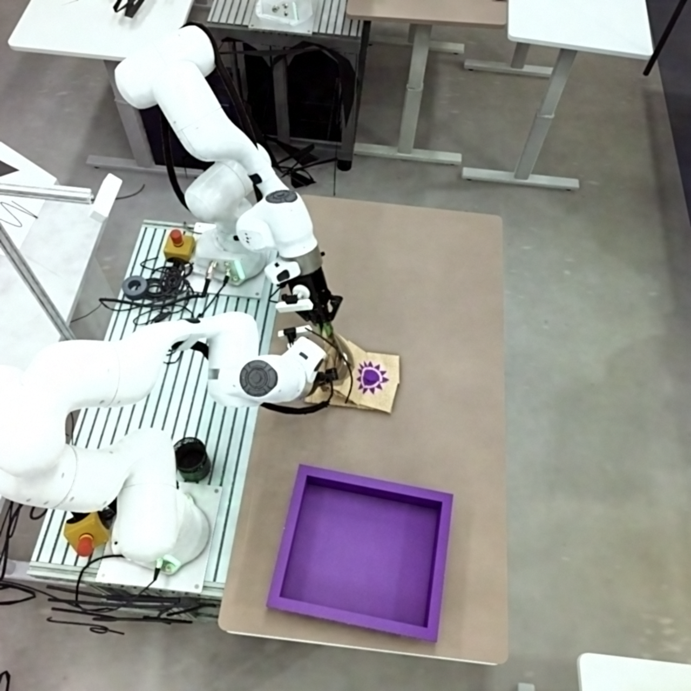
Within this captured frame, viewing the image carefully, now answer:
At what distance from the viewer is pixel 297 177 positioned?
3.081 metres

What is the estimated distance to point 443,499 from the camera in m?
1.422

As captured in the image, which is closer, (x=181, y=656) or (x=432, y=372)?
(x=432, y=372)

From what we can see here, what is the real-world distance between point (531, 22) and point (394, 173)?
3.134ft

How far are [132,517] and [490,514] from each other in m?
0.780

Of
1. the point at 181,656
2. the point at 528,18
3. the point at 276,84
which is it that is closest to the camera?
the point at 181,656

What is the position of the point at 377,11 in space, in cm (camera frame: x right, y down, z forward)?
(11.7, -122.1, 237.1)

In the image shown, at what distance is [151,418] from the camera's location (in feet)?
5.610

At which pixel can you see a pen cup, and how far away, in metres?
[193, 460], 1.654 metres

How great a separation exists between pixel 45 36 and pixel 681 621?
3050 millimetres

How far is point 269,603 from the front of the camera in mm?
1306

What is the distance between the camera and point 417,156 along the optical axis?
315.3 cm

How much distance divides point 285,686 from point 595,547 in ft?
3.817

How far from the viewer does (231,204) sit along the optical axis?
163.1 cm

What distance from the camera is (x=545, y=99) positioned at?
8.849 ft

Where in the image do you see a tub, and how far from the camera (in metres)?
(337,575), 1.397 metres

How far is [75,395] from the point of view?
1.002m

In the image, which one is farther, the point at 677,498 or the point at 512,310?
the point at 512,310

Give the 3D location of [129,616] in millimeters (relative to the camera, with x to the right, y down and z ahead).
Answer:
(-710, 891, 2138)
